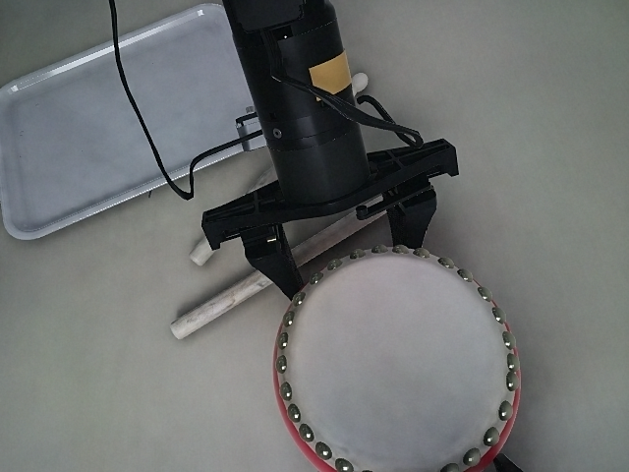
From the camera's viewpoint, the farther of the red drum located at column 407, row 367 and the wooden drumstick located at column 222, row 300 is the wooden drumstick.
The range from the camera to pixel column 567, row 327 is three hundred thirty-three millimetres.
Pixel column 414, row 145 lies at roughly two hundred sixty millimetres from the camera.
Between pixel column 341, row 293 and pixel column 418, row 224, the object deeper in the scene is pixel column 418, row 224.
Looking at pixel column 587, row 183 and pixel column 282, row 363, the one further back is pixel column 587, row 183.
